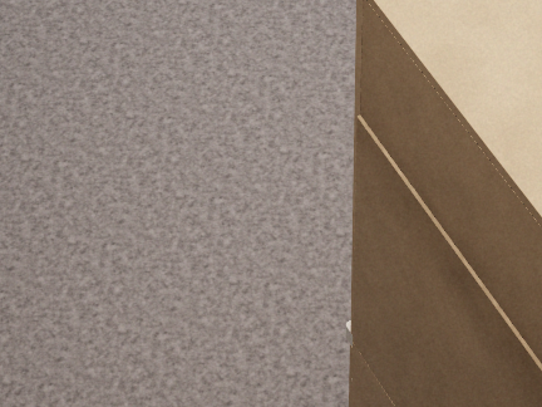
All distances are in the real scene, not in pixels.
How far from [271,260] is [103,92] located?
0.380m

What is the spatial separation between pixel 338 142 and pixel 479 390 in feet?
4.007

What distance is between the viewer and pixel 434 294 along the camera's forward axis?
1.291 m

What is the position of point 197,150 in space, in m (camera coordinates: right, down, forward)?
(-0.101, -0.074, 2.483)

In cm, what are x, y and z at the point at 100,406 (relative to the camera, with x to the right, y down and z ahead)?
(-21.2, 25.2, 224.1)

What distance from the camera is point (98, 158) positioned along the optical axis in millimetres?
2478

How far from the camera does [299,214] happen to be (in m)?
2.412

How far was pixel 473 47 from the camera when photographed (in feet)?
3.782

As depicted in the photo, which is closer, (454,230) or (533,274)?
(533,274)

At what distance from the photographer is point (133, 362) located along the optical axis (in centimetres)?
227.8

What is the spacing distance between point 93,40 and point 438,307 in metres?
1.404

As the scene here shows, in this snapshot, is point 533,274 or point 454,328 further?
point 454,328

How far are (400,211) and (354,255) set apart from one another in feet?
0.490

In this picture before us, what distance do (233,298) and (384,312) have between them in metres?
0.928

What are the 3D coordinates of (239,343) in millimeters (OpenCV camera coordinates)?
(-41, 178, 2291)

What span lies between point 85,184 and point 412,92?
4.319 feet

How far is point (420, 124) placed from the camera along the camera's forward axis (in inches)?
46.91

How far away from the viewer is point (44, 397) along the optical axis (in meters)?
2.251

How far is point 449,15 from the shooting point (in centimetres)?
117.0

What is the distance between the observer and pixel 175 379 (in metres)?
2.261
